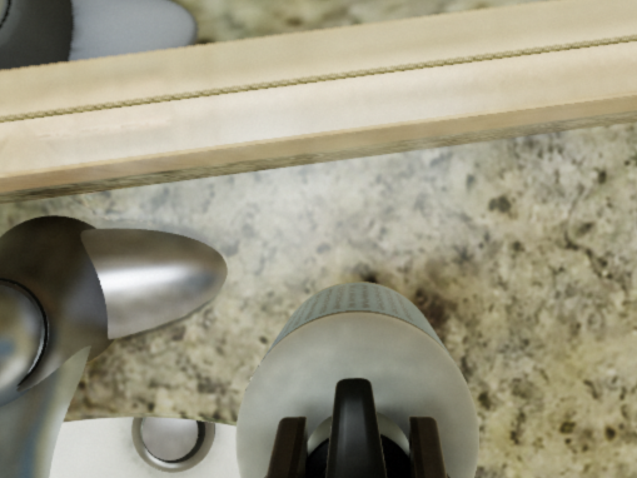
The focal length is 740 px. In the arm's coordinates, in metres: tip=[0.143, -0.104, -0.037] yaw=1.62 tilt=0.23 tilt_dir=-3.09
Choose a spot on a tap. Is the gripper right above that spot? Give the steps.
Tap: pixel (139, 285)
Going straight down, the gripper lands at: (359, 441)
Error right in the picture ~ -0.100 m
Error up in the picture ~ 0.022 m
Picture right, in the arm's axes = (cos(yaw), sin(yaw)) = (cos(1.62), sin(1.62)) = (-0.049, 0.999)
Picture up, in the arm's axes = (-sin(yaw), cos(yaw)) = (-0.999, -0.049)
Move = error right * picture right + error up * picture up = -0.100 * (-0.049, 0.999) + 0.022 * (-0.999, -0.049) = (-0.017, -0.101) m
Goal = tip + move = (0.143, -0.104) + (-0.017, -0.101) = (0.126, -0.205) m
Length of the move = sqrt((-0.017)**2 + (-0.101)**2) = 0.102 m
Lined up (within 0.02 m)? 0.102 >= 0.02, so no
